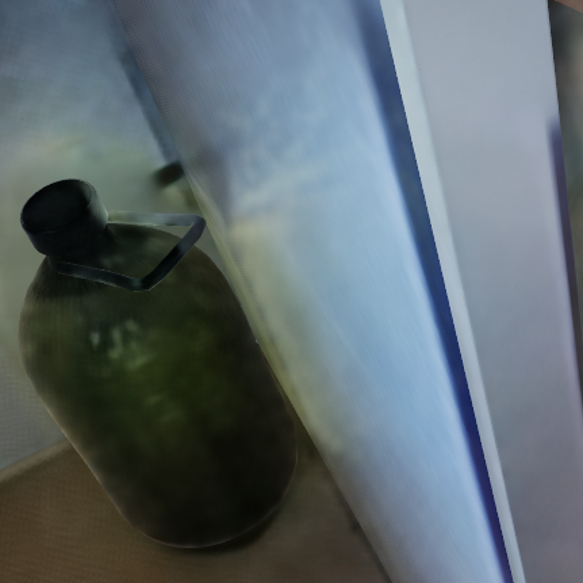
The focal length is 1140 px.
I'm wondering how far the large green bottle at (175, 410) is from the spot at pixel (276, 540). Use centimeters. Roughly 16.0 centimeters.
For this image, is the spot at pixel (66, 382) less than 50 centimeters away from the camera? No.
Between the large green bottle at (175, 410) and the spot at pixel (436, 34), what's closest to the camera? The spot at pixel (436, 34).
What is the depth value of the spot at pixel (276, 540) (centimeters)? Roughly 84.6 centimeters.
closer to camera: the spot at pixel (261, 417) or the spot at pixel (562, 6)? The spot at pixel (562, 6).
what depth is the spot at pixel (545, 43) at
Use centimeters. Roughly 19.3 centimeters.
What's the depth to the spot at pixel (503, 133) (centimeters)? Roughly 20.0 centimeters.
